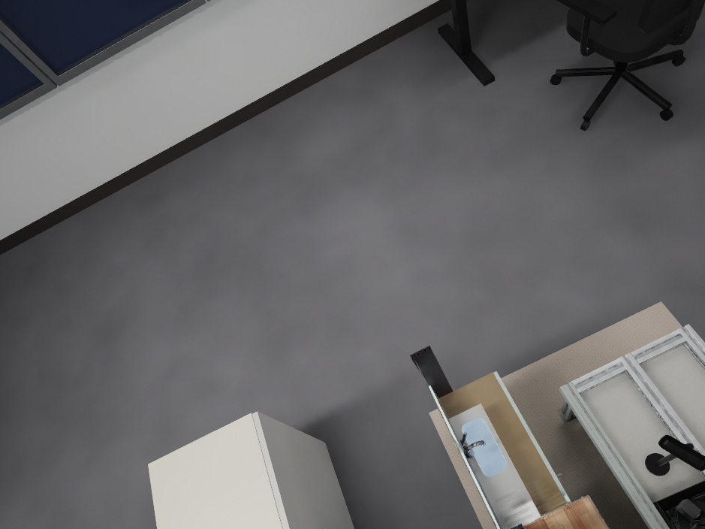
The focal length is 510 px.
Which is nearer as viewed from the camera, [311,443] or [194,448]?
[194,448]

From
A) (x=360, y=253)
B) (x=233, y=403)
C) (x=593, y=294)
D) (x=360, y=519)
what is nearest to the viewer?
(x=360, y=519)

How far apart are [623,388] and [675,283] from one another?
0.80 metres

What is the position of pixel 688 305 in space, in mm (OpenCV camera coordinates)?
(1352, 165, 2051)

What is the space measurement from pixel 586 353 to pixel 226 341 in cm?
170.1

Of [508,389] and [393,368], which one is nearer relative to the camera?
[508,389]

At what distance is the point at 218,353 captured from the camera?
8.520ft

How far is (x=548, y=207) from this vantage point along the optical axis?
2427mm

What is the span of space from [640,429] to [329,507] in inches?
42.21

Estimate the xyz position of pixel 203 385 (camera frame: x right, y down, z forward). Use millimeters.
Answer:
(-749, 607, 2539)

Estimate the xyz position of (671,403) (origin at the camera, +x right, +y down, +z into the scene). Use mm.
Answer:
(946, 411, 1510)

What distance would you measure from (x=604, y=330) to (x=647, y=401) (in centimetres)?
62.1

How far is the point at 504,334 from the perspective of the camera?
2.21 metres

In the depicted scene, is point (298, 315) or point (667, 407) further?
point (298, 315)

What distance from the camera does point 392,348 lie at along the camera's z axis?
2.33m

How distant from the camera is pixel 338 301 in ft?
8.30

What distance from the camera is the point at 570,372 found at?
206.5 centimetres

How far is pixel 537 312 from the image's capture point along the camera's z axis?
221.6 centimetres

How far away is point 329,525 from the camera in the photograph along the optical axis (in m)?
1.76

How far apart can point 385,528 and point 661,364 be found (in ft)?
3.89

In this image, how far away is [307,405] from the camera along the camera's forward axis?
2.33 m

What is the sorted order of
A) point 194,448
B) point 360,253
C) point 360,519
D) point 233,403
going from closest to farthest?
point 194,448
point 360,519
point 233,403
point 360,253

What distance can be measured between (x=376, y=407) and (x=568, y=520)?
0.96 m
